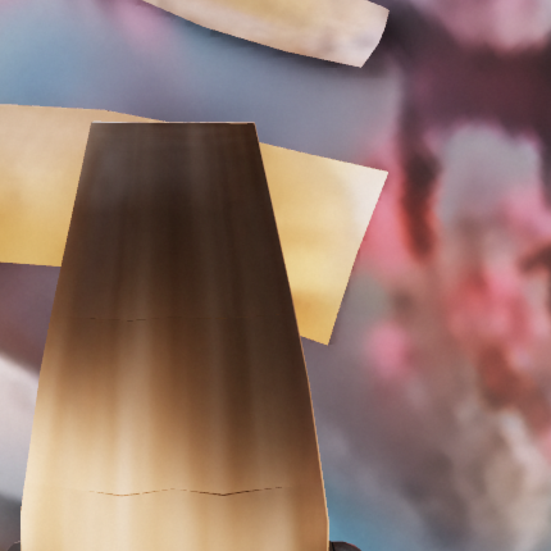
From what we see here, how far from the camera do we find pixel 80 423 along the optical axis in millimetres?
81

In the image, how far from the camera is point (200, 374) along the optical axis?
0.080 meters

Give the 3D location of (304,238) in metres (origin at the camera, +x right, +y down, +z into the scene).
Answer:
(0.004, -0.005, 0.122)

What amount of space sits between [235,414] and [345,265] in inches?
1.87

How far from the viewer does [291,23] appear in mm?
105

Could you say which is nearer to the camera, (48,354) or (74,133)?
(48,354)

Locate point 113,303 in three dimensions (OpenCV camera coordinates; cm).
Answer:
(-1.5, 0.3, 7.7)

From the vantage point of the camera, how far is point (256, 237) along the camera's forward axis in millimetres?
77

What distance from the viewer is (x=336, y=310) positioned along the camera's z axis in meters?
0.127

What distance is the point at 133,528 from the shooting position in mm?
85

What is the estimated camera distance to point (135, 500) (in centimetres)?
8.3

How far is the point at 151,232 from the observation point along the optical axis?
0.249ft

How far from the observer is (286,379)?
0.081 metres

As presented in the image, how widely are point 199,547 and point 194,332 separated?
0.024m

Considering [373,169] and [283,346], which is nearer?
[283,346]

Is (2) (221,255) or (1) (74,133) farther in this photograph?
(1) (74,133)

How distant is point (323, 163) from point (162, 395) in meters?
0.049

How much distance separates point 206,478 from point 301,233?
0.048m

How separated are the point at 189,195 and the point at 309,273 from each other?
5.0 cm

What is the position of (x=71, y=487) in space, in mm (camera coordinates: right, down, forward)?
(-21, 22, 83)
